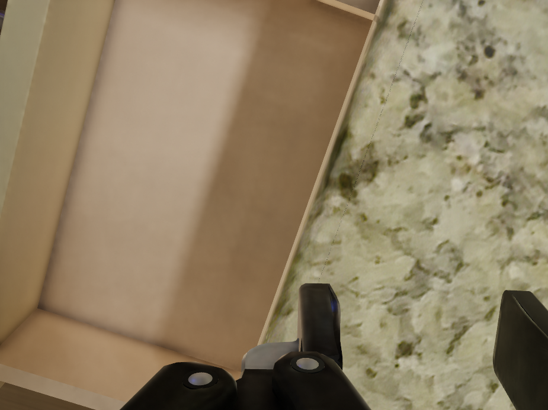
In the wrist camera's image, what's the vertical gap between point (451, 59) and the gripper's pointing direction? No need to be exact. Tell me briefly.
Estimate: 0.05 meters up.
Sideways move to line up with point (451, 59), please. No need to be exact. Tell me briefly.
Roughly 0.03 meters to the right.
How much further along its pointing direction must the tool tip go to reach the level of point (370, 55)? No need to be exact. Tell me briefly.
0.12 meters more.
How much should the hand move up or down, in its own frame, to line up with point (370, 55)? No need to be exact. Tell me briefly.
Target offset 0.05 meters up.
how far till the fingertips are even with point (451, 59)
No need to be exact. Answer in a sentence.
I'd say 0.11 meters.
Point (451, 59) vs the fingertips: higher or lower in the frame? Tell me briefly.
In the frame, point (451, 59) appears higher than the fingertips.
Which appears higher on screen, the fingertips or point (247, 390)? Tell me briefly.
The fingertips are higher in the frame.
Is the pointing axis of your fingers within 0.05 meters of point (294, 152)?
Yes
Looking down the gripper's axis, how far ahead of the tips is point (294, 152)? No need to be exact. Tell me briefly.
Estimated 0.25 meters.
